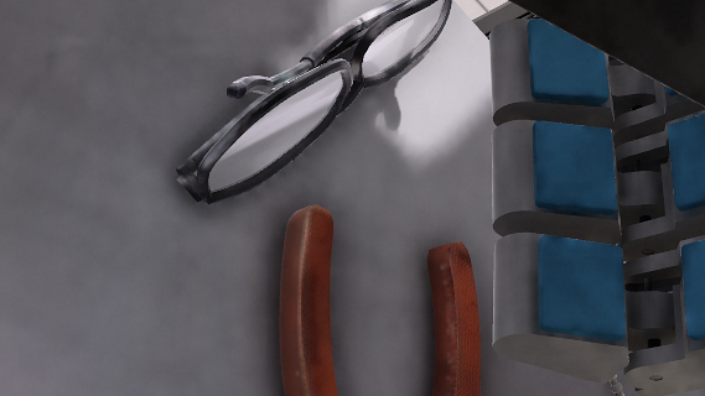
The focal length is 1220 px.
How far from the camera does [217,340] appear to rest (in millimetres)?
325

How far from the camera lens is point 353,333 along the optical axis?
0.354m

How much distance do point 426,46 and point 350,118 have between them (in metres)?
0.044

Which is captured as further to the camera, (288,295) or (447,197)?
(447,197)

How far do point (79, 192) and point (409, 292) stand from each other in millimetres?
110

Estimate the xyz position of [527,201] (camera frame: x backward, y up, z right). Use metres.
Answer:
(-0.271, -0.001, 0.039)

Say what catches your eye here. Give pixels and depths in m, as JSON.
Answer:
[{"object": "black eyeglasses", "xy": [281, 139], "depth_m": 0.351}]

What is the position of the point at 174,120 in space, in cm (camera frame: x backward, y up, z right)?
(-33.5, 2.1, -4.9)

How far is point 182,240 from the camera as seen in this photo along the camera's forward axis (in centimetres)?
32.7

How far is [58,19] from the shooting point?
1.053 feet

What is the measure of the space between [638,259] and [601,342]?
28 mm

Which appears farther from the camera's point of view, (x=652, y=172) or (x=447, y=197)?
(x=447, y=197)

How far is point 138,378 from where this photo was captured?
308mm

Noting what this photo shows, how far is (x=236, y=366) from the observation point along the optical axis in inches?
12.86

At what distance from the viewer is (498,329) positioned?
25.8 centimetres

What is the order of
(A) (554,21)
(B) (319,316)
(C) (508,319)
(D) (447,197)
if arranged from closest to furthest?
(A) (554,21)
(C) (508,319)
(B) (319,316)
(D) (447,197)

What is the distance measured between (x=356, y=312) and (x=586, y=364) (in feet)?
0.345

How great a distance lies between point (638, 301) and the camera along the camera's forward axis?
0.879 ft
